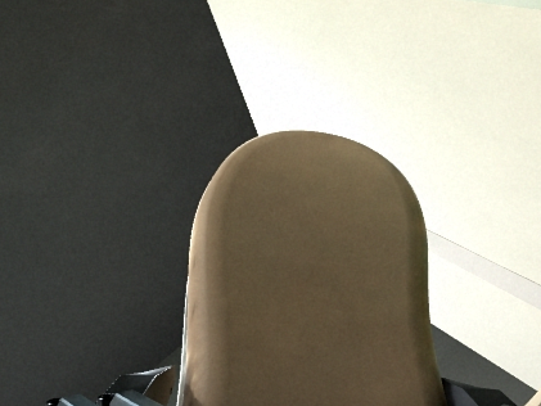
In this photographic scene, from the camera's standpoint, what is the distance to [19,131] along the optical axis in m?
1.662

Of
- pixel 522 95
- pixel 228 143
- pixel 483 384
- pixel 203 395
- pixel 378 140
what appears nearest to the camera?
pixel 203 395

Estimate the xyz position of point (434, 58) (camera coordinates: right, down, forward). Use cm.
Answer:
(19.9, -17.5, 66.2)

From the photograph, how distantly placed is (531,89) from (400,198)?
1.308ft

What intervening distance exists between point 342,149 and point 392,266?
0.304ft

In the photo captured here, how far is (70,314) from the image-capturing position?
6.585ft

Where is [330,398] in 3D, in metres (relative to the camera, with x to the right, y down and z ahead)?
(0.020, 0.066, 0.177)

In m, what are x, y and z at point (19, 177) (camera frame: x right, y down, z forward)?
(-0.798, -0.079, 1.712)

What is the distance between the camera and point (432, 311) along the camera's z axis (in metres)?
1.078

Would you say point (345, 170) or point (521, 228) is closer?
point (345, 170)

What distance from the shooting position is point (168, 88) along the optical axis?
1.922 metres

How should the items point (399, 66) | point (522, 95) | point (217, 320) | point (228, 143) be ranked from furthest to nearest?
1. point (228, 143)
2. point (399, 66)
3. point (522, 95)
4. point (217, 320)

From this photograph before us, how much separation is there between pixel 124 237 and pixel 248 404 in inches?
76.36

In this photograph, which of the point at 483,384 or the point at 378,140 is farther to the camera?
the point at 483,384

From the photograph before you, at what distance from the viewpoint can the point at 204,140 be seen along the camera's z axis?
209.9 centimetres

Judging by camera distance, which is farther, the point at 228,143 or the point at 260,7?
the point at 228,143

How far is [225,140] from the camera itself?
7.088ft

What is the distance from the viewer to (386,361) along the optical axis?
192mm

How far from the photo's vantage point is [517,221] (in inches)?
28.50

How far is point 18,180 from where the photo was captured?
1.712 metres

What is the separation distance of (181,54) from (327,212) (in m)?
1.768

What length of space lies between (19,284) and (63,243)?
20.0 centimetres

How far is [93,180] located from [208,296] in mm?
1772
